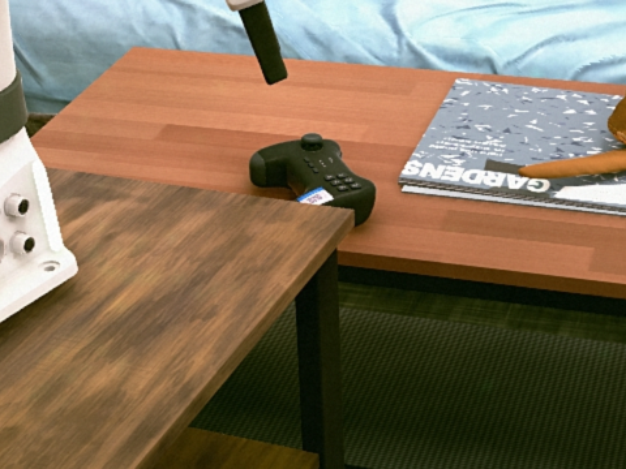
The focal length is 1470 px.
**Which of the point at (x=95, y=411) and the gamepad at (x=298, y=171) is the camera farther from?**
the gamepad at (x=298, y=171)

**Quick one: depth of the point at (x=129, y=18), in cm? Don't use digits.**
two hundred eleven centimetres

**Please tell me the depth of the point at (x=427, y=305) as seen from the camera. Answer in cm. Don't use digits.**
two hundred eighteen centimetres

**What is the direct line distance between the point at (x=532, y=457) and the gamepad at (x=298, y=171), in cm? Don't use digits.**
forty-four centimetres

